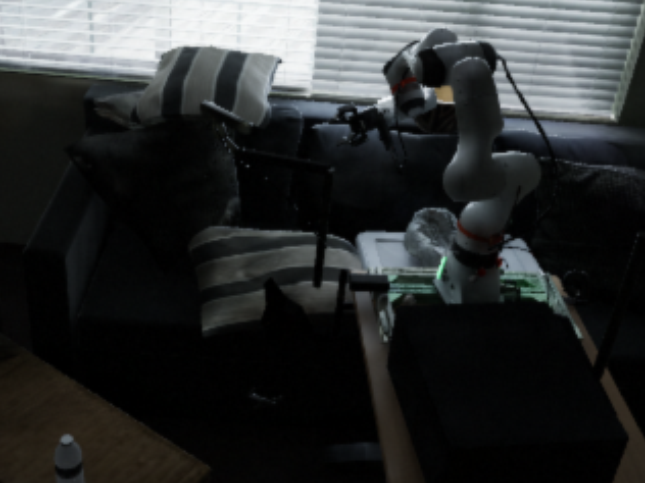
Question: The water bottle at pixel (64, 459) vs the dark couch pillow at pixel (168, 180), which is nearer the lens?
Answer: water bottle

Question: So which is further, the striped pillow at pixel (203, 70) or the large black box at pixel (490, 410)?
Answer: striped pillow

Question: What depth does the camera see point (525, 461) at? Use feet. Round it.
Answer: 5

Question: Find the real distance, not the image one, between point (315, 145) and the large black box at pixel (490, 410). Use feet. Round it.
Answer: 5

